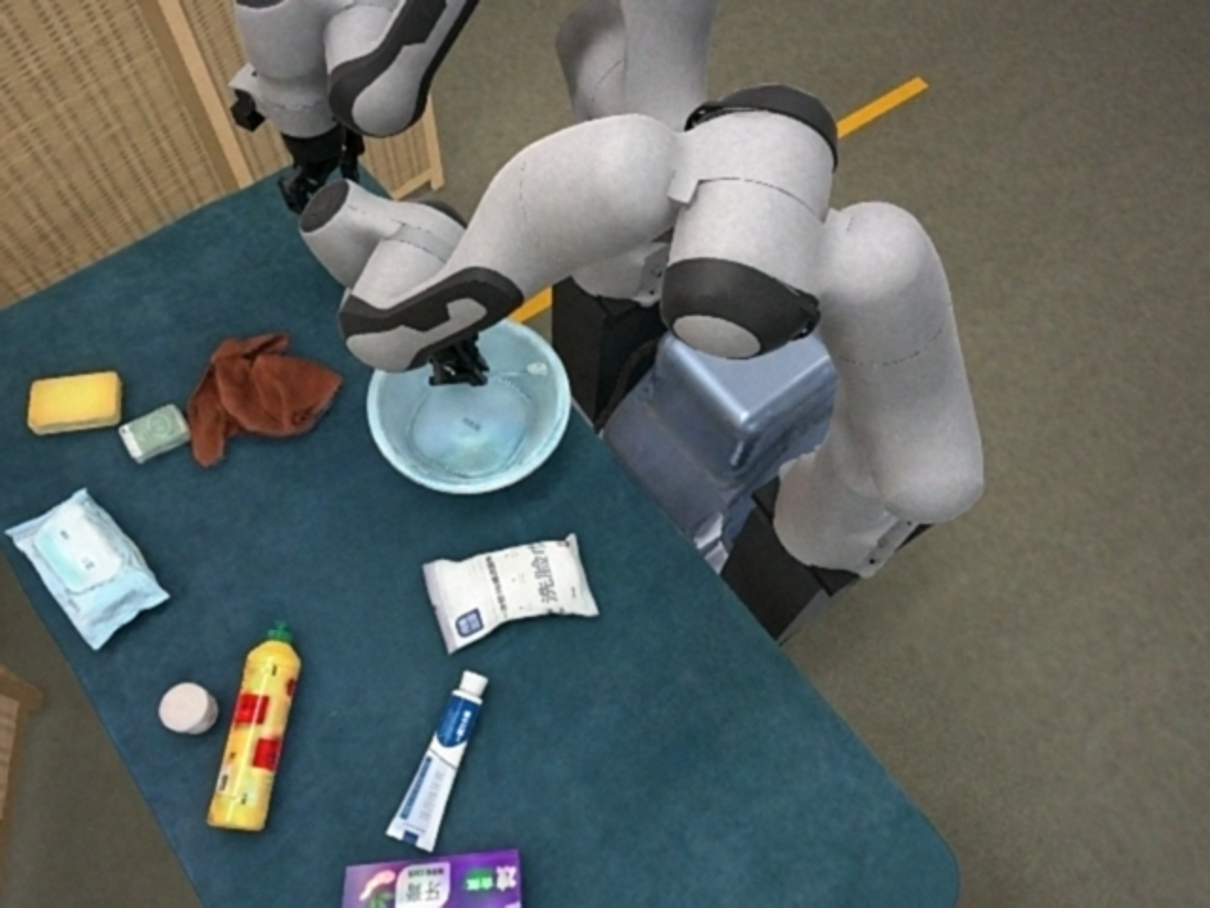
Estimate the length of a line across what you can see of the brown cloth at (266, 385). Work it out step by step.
True span ≈ 18.8 cm
Edge pixels: (187, 413), (323, 366)
Span in pixels = √((323 − 187)² + (413 − 366)²) = 144 px
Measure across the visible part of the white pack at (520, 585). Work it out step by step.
True span ≈ 19.3 cm
Edge pixels: (435, 609), (583, 569)
Span in pixels = √((583 − 435)² + (609 − 569)²) = 153 px
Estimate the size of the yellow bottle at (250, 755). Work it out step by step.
True span ≈ 20.5 cm
Edge pixels: (234, 828), (276, 641)
Span in pixels = √((276 − 234)² + (828 − 641)²) = 192 px
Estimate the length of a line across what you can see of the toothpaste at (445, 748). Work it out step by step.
True span ≈ 17.8 cm
Edge pixels: (408, 843), (469, 692)
Span in pixels = √((469 − 408)² + (843 − 692)²) = 163 px
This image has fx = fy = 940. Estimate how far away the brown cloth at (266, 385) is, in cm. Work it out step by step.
Depth = focal length × true span ÷ span in pixels = 940 × 18.8 ÷ 144 = 122.7 cm
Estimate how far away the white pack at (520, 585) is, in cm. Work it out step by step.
Depth = focal length × true span ÷ span in pixels = 940 × 19.3 ÷ 153 = 118.6 cm
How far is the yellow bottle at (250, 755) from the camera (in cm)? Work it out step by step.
Depth = focal length × true span ÷ span in pixels = 940 × 20.5 ÷ 192 = 100.4 cm
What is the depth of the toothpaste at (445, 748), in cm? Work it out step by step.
Depth = focal length × true span ÷ span in pixels = 940 × 17.8 ÷ 163 = 102.7 cm
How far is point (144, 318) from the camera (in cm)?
135.4
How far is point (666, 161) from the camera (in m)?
0.696
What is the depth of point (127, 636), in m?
1.159
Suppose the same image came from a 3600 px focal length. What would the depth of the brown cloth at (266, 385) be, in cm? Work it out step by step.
Depth = focal length × true span ÷ span in pixels = 3600 × 18.8 ÷ 144 = 470.0 cm
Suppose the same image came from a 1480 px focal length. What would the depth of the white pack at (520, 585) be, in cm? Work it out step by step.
Depth = focal length × true span ÷ span in pixels = 1480 × 19.3 ÷ 153 = 186.7 cm
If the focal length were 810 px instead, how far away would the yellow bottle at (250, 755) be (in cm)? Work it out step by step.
Depth = focal length × true span ÷ span in pixels = 810 × 20.5 ÷ 192 = 86.5 cm
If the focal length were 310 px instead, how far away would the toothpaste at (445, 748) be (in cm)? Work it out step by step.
Depth = focal length × true span ÷ span in pixels = 310 × 17.8 ÷ 163 = 33.9 cm
